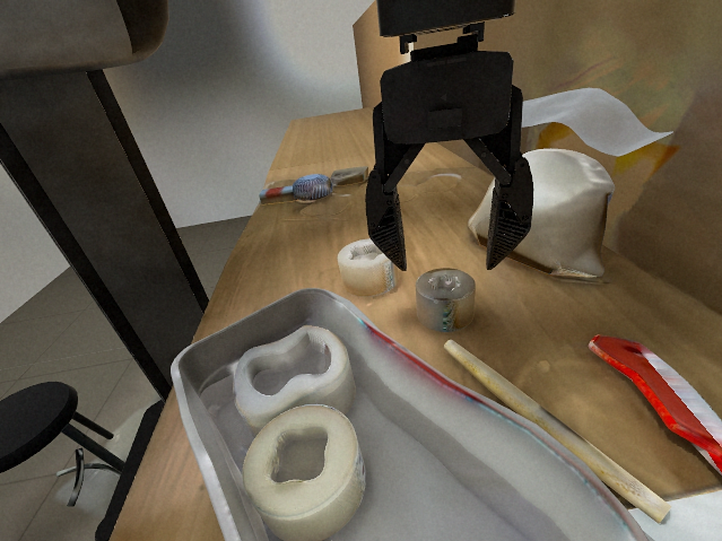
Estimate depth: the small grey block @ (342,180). 28.8 inches, roughly.
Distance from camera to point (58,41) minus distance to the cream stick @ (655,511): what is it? Around 2.9 inches, I think.
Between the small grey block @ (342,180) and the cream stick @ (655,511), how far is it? About 26.4 inches apart.
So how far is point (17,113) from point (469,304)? Approximately 21.6 inches.
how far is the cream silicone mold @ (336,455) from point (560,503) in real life Just about 4.2 inches.
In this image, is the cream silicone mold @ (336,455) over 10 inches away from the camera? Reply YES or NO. NO.
